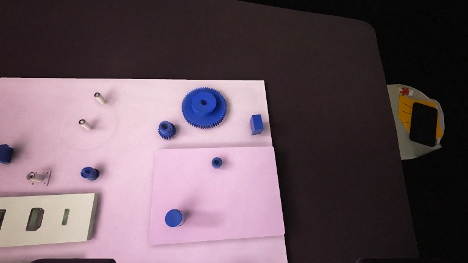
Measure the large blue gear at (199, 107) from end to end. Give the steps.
True span ~ 6.2 cm
Opposite edges: (181, 107), (226, 107)
Span in pixels = 226 - 181 = 45 px
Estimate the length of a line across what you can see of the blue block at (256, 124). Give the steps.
True span ~ 2.5 cm
Opposite edges: (254, 115), (258, 133)
Span in pixels = sqrt((258 - 254)**2 + (133 - 115)**2) = 18 px
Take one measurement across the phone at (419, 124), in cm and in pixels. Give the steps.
True span ~ 8.7 cm
Opposite edges: (410, 123), (436, 126)
Span in pixels = sqrt((436 - 410)**2 + (126 - 123)**2) = 26 px
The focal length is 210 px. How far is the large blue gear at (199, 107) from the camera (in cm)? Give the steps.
Depth = focal length * true span / span in pixels = 210 * 6.2 / 45 = 28.9 cm
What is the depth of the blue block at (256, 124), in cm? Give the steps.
Depth = focal length * true span / span in pixels = 210 * 2.5 / 18 = 29.2 cm
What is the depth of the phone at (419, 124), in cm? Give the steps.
Depth = focal length * true span / span in pixels = 210 * 8.7 / 26 = 70.3 cm
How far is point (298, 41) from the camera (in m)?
0.38
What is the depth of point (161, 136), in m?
0.27
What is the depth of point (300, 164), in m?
0.29
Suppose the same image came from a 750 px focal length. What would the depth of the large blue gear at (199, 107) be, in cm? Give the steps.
Depth = focal length * true span / span in pixels = 750 * 6.2 / 45 = 103.3 cm
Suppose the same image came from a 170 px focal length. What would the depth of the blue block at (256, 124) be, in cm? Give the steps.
Depth = focal length * true span / span in pixels = 170 * 2.5 / 18 = 23.6 cm
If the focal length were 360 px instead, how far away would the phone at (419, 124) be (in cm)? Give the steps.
Depth = focal length * true span / span in pixels = 360 * 8.7 / 26 = 120.5 cm
